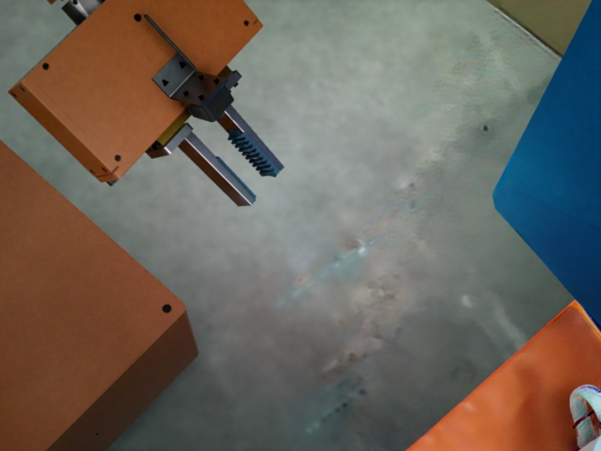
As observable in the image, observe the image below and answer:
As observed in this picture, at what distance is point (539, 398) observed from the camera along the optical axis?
687 mm

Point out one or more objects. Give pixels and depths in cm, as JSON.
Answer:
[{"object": "white mug", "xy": [586, 431], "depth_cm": 64.5}]

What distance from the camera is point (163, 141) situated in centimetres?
58.6

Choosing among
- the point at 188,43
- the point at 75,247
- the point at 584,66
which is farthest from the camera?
the point at 75,247

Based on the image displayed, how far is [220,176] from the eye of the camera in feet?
2.02

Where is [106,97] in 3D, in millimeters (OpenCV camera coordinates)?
(-127, -84, 562)

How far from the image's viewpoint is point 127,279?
1.15 m

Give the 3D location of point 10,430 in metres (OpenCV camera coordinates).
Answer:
(-0.360, 0.254, 1.062)

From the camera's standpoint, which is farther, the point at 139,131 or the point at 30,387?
the point at 30,387

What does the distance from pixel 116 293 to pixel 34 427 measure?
199 millimetres

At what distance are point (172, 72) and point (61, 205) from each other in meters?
0.66

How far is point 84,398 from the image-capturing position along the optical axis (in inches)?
42.53

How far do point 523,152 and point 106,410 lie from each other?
707 millimetres

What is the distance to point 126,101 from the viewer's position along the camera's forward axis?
1.865ft

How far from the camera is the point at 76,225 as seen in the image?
1.18 metres

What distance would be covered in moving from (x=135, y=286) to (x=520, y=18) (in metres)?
0.95

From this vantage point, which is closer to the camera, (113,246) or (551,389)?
(551,389)

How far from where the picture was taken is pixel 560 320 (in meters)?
0.71
